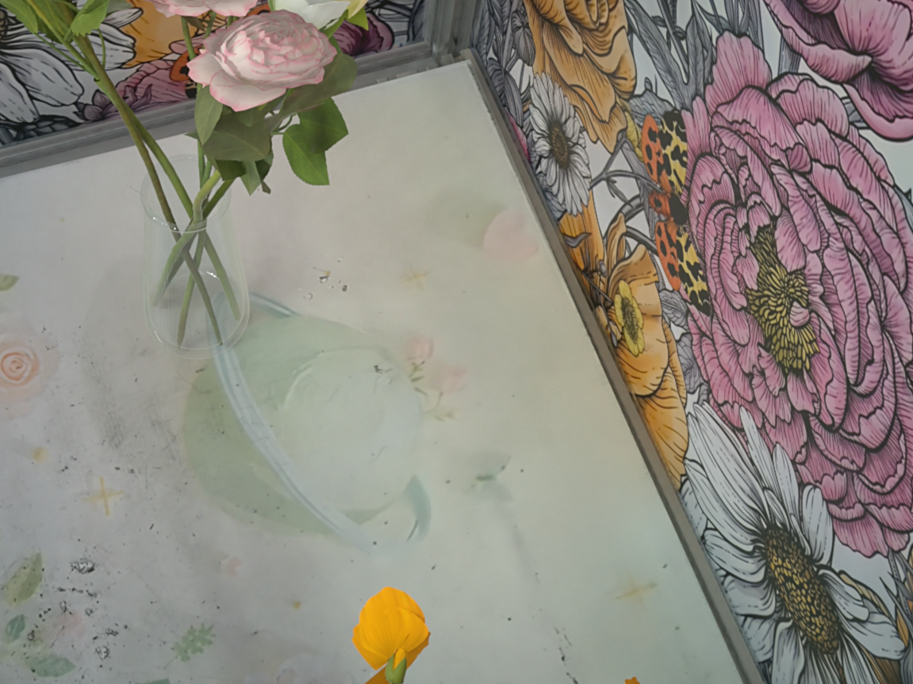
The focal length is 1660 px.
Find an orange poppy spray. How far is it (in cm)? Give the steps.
Location: (383, 616)
Edge pixels: (369, 665), (413, 599)
Size in pixels = √((413 - 369)² + (665 - 599)²) = 79 px
True size ≈ 5.0 cm
Distance = focal length × true size / size in pixels = 1660 × 5.0 / 79 = 105.1 cm
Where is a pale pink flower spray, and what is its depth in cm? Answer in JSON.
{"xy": [254, 62], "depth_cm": 90.6}
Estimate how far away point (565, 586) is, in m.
1.317
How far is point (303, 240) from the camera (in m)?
1.446
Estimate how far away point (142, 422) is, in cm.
135.4
